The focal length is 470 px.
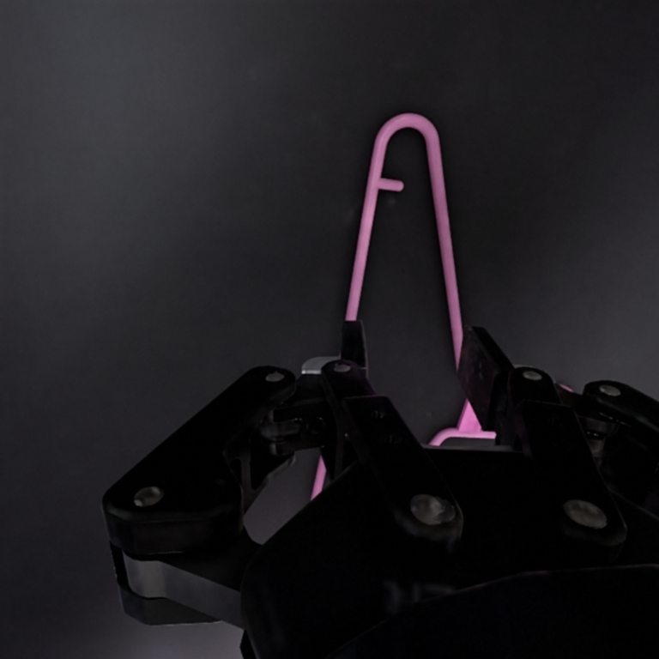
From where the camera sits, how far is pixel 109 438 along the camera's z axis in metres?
0.337

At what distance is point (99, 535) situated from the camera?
380 millimetres

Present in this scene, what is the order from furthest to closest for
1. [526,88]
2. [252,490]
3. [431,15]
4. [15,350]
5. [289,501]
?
[289,501]
[15,350]
[526,88]
[431,15]
[252,490]

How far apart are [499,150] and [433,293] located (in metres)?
0.095

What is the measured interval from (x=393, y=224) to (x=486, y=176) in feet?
0.205

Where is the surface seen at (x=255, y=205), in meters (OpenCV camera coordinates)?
(-0.043, -0.072, 0.274)

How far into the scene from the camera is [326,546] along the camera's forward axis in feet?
0.254

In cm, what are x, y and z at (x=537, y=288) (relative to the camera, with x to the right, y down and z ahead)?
(14.4, -2.8, 32.6)

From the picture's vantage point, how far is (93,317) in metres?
0.293

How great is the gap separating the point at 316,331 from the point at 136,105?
16.6 centimetres

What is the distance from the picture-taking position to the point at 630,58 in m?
0.263

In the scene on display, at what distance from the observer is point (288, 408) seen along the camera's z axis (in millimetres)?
123

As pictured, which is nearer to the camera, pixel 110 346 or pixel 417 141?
pixel 417 141

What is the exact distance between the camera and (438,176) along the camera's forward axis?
0.274 meters

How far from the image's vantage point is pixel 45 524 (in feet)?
1.205

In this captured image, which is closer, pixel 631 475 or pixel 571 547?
pixel 571 547
